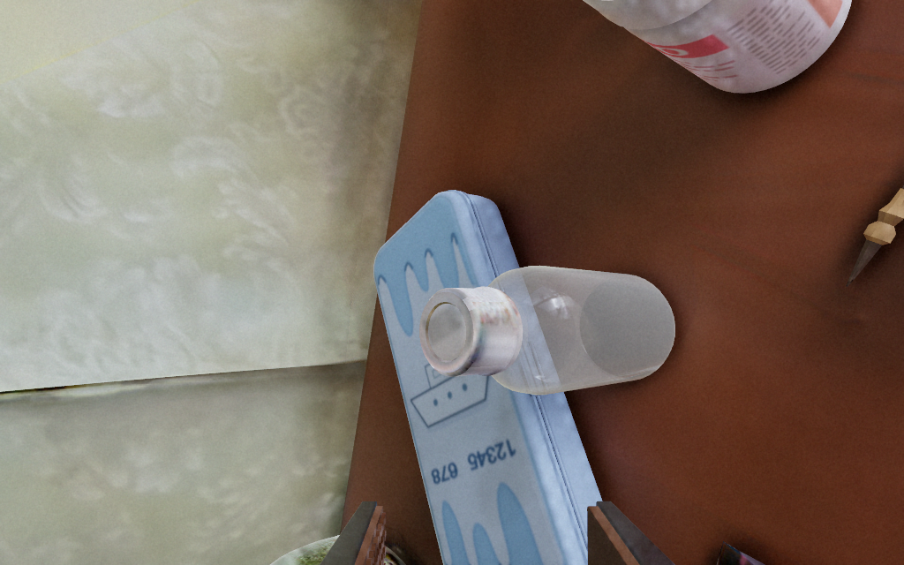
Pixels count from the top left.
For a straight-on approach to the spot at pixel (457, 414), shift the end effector 0.3 inches left and 0.6 inches up.
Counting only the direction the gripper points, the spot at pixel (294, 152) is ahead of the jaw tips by 7.5 inches.
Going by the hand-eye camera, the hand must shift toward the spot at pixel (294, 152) up.
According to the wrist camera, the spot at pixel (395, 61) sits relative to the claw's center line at 9.7 inches up.
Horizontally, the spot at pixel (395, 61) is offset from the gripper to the left.
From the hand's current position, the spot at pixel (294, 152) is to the left.
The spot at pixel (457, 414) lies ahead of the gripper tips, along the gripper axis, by 3.8 inches.
